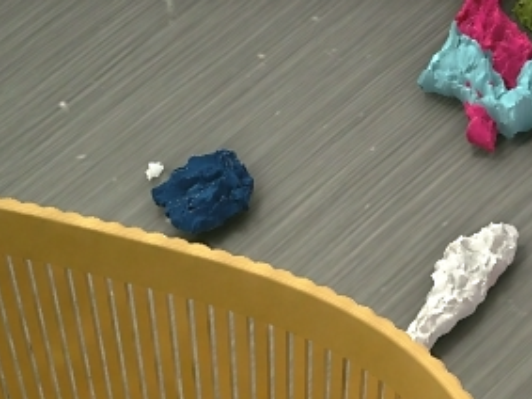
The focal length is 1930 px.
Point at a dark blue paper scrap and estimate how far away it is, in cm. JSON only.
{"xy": [209, 185], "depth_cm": 84.3}
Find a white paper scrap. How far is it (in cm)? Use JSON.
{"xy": [465, 258], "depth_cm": 81.8}
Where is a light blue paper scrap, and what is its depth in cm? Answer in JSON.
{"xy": [514, 111], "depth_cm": 86.1}
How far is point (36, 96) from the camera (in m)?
0.901
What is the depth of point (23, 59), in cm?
91.5
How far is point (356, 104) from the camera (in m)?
0.892
